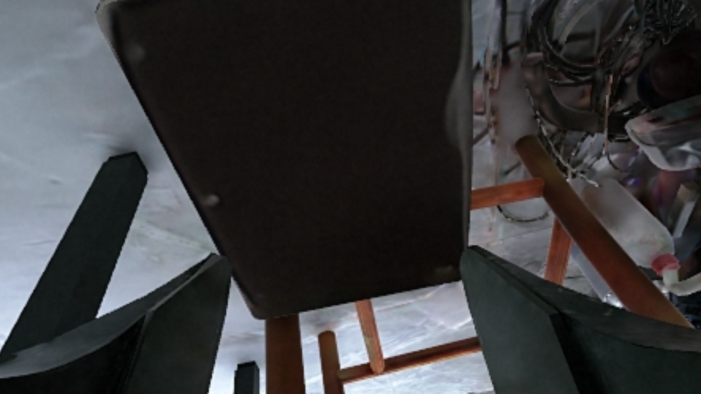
Question: Which way, and how far, should the hand shift sideways to be centered on the dark brown low stool at (309,90)? [mm] Leave out the unit. Count right as positive.
Answer: -17

Question: Approach-axis distance from fingertips to the dark brown low stool at (309,90), please. [mm] Leave out the unit.
Answer: 142

Question: Follow the gripper's pointing line: does it get within 50 mm of the point at (306,65)?
Answer: Yes.

Question: Give the horizontal offset in the image from the fingertips to the point at (222,86). [mm] Leave out the unit. Use signs: + is right.
Answer: -69

Question: is the point at (301,125) more right than the gripper fingers
Answer: No.

Question: Give me the depth of the point at (306,65). [mm] Leave out the unit.
Answer: 256

Question: After going 66 mm forward, am I still short of the point at (301,125)?
Answer: Yes.

